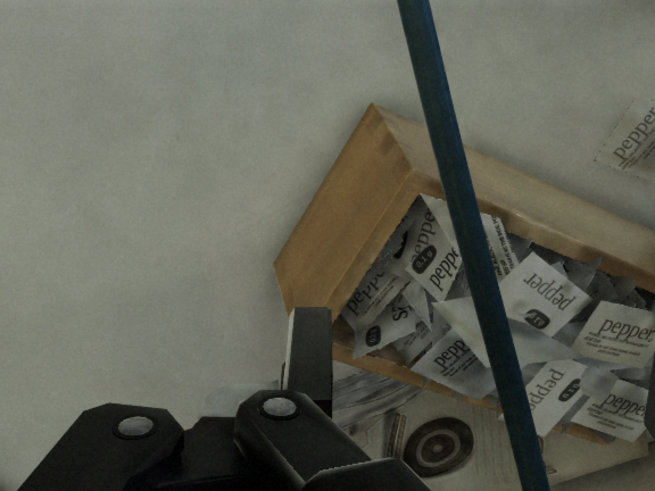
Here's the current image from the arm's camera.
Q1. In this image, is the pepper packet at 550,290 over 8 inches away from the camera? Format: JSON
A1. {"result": true}

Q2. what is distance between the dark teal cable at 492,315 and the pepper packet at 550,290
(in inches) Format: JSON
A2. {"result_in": 4.1}

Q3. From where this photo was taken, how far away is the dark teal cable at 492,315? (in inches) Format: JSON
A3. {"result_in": 10.4}

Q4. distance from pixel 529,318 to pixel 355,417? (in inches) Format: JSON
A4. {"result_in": 5.7}

